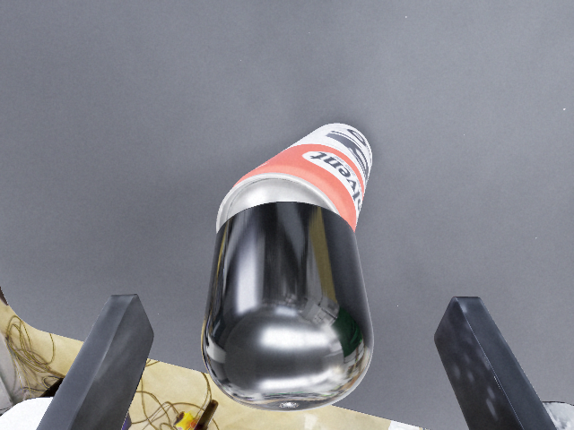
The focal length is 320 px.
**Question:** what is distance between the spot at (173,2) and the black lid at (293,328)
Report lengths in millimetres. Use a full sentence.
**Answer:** The real-world distance between the spot at (173,2) and the black lid at (293,328) is approximately 258 mm.

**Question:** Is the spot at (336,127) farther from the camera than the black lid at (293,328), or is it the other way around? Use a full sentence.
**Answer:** Comparing the black lid at (293,328) and the spot at (336,127), the more distant object is the spot at (336,127).

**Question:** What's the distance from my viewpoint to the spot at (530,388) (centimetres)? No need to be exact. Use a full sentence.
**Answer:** The spot at (530,388) is at a depth of 7 cm.

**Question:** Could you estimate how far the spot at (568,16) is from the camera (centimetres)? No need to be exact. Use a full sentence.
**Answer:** Along the camera's viewing axis, the spot at (568,16) is 18 cm out.

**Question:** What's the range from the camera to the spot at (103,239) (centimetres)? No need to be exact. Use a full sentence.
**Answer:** Looking through the camera, the spot at (103,239) is about 35 cm away.

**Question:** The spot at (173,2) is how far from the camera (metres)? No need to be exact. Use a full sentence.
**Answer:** The range from the camera to the spot at (173,2) is 0.24 m.

